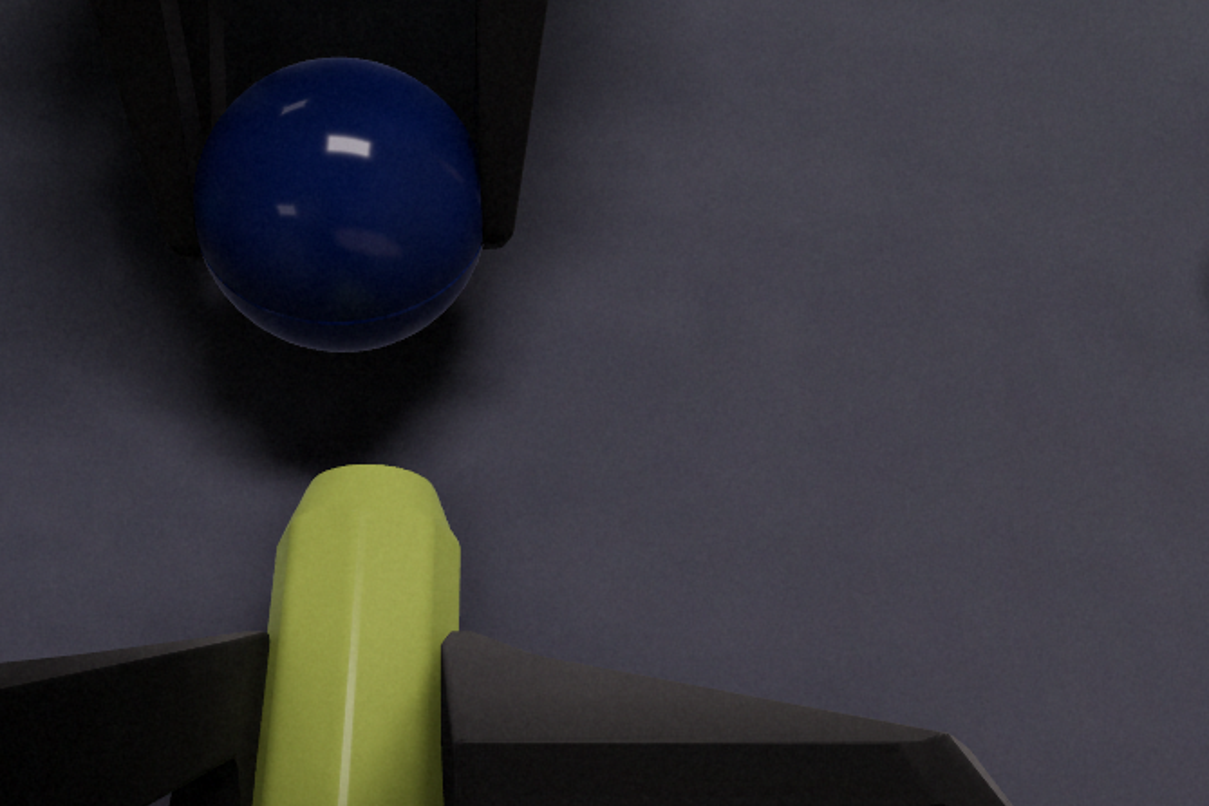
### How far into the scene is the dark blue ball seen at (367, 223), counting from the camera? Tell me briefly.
Roughly 4.6 inches from the viewpoint.

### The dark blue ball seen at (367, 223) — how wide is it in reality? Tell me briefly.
Probably around 1.2 inches.

